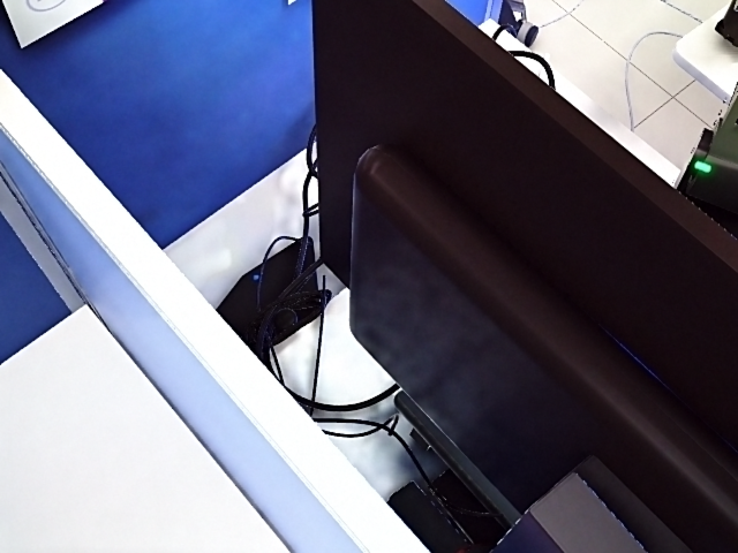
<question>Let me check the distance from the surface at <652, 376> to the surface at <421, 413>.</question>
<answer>14.0 inches</answer>
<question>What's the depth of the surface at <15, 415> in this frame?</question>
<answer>34.1 inches</answer>
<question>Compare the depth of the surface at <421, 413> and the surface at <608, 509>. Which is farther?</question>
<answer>the surface at <421, 413></answer>
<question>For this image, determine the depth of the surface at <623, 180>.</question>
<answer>14.0 inches</answer>
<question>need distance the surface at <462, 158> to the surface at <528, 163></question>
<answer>2.0 inches</answer>
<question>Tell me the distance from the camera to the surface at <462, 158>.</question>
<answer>17.5 inches</answer>
